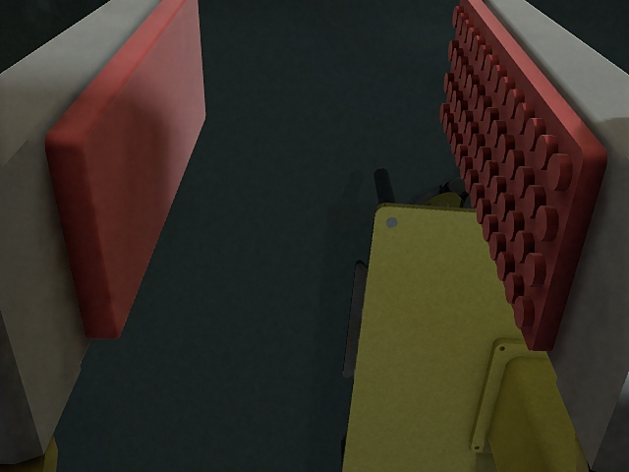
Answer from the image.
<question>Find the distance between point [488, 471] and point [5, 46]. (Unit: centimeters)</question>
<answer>Roughly 79.0 centimeters.</answer>
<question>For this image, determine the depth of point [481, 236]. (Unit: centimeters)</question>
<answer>It's about 72.9 centimeters away.</answer>
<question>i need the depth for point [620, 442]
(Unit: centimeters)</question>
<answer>It's 5.1 centimeters away.</answer>
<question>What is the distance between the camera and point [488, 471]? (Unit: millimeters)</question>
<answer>Depth: 895 millimeters.</answer>
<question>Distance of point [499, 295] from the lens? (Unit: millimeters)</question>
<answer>It's roughly 764 millimeters from the lens.</answer>
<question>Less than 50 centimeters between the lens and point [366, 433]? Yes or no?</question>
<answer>No.</answer>
